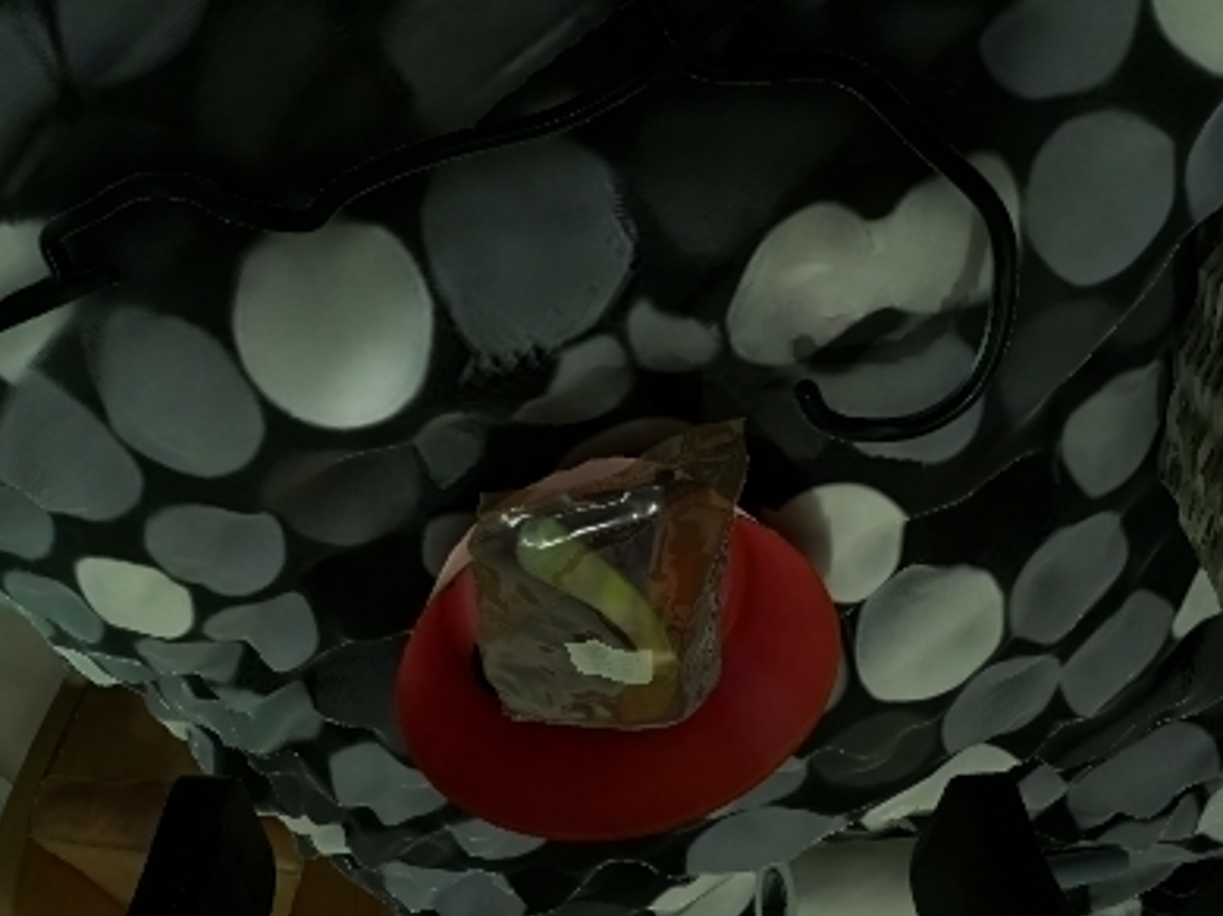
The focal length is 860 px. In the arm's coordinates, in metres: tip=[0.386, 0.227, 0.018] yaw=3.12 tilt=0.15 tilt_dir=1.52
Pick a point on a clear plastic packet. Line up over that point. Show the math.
Clear plastic packet: at (644, 556)
Spot straight below the gripper: (585, 332)
Gap right in the image: about 0.012 m
Gap up in the image: about -0.032 m
Image right, in the arm's axes = (cos(yaw), sin(yaw)) = (cos(3.12), sin(3.12)) = (-1.000, 0.022)
Image up, in the arm's axes = (-sin(yaw), cos(yaw)) = (-0.022, -1.000)
Move = gap right * image right + gap up * image up = 0.012 * (-1.000, 0.022) + (-0.032) * (-0.022, -1.000) = (-0.011, 0.032) m
New position = tip + move = (0.386, 0.227) + (-0.011, 0.032) = (0.375, 0.259) m
Distance to move = sqrt((-0.011)^2 + 0.032^2) = 0.034 m
Lined up before the move (within 0.02 m)? 0.034 >= 0.02, so no
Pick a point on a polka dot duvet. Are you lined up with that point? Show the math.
Polka dot duvet: at (274, 704)
Spot straight below the gripper: (585, 332)
Gap right in the image: about -0.109 m
Gap up in the image: about -0.161 m
Image right, in the arm's axes = (cos(yaw), sin(yaw)) = (cos(3.12), sin(3.12)) = (-1.000, 0.022)
Image up, in the arm's axes = (-sin(yaw), cos(yaw)) = (-0.022, -1.000)
Move = gap right * image right + gap up * image up = -0.109 * (-1.000, 0.022) + (-0.161) * (-0.022, -1.000) = (0.113, 0.159) m
New position = tip + move = (0.386, 0.227) + (0.113, 0.159) = (0.499, 0.386) m
Distance to move = sqrt(0.113^2 + 0.159^2) = 0.195 m
Lined up (within 0.02 m)? 0.195 >= 0.02, so no
